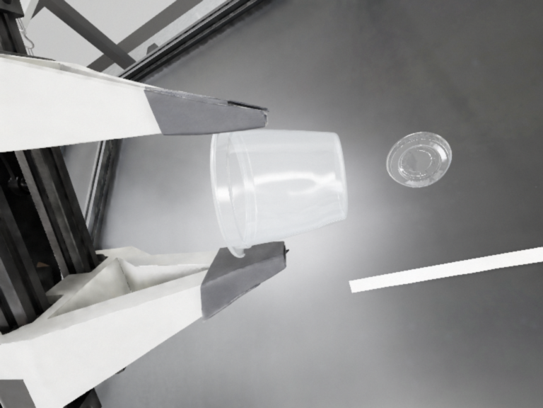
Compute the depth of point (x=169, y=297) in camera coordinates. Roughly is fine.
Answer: 10 cm.
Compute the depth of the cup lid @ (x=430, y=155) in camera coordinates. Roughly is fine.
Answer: 25 cm.
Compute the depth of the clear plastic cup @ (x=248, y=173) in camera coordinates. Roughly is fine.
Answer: 9 cm.
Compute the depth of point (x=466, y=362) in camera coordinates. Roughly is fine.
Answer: 20 cm.
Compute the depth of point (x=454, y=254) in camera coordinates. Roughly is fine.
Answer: 23 cm.
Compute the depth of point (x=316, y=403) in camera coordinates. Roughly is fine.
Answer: 24 cm.
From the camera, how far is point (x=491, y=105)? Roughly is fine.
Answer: 25 cm.
